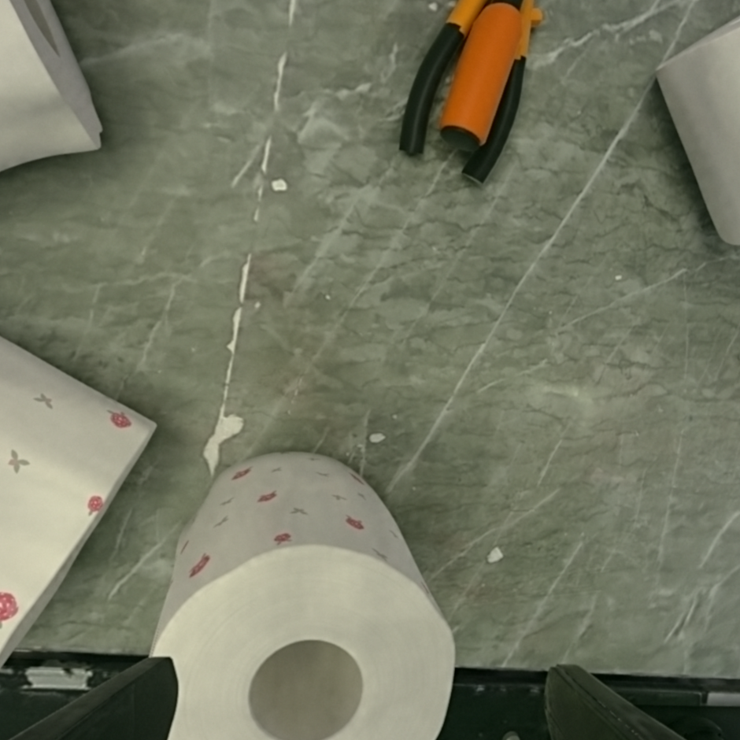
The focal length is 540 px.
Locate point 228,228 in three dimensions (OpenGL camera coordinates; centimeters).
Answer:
(-7.0, 7.0, -27.2)

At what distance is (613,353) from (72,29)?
32.5cm

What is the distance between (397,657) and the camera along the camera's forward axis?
194 mm

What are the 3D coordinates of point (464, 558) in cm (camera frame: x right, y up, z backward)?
(5.7, -11.2, -32.4)

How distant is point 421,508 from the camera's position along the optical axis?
0.314 metres

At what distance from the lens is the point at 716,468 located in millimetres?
353

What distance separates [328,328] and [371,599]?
0.472 feet

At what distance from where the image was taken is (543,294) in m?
0.312

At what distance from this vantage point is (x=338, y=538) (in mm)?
192

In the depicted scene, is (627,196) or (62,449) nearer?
(62,449)

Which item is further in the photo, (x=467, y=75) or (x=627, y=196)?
(x=627, y=196)

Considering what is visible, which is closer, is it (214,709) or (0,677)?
(214,709)

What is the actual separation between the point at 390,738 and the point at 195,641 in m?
0.081

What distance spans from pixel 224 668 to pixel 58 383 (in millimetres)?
121

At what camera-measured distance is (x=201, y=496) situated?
28.7 centimetres

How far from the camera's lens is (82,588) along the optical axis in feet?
0.921

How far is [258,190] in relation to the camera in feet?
0.894
